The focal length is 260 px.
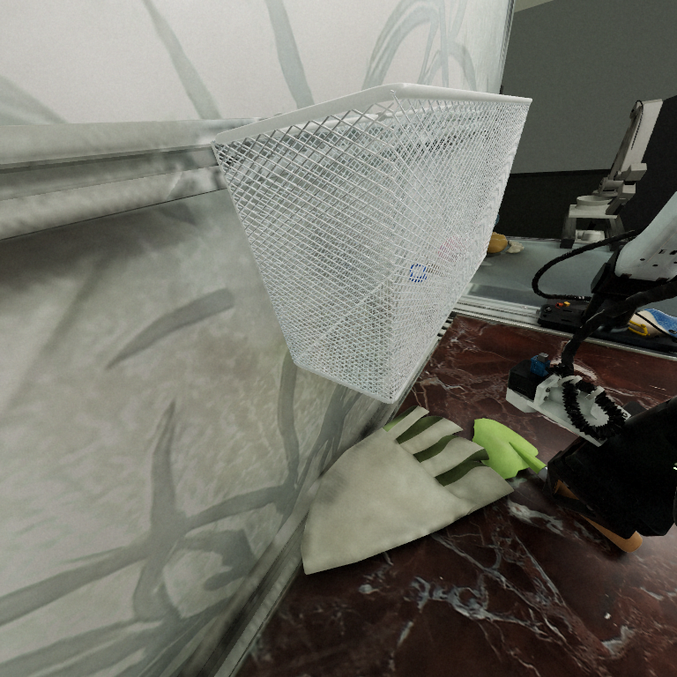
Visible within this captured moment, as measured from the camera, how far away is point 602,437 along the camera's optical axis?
218 millimetres

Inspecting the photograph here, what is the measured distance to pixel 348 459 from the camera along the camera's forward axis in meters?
0.35

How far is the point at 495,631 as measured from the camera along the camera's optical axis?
9.00 inches

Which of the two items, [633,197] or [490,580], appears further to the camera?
[633,197]

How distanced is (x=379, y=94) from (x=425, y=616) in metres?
0.37

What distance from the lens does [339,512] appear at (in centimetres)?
29.9

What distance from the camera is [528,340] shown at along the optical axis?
0.52 meters

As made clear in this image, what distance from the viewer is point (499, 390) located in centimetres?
43.2

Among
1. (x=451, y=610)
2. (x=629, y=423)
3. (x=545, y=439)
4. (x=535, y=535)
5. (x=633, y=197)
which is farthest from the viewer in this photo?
(x=633, y=197)

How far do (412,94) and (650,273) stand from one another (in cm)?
51.9

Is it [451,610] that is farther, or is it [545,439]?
[545,439]

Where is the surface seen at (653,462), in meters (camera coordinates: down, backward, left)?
(0.090, -0.192, -0.229)

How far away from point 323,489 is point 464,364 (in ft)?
1.08

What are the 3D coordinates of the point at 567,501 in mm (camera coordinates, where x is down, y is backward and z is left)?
(164, -266, -231)

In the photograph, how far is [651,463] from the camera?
0.634 feet

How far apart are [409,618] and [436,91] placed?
37.9 centimetres

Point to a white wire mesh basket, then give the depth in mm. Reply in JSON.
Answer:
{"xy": [260, 130], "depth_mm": 112}

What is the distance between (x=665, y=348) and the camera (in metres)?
0.45
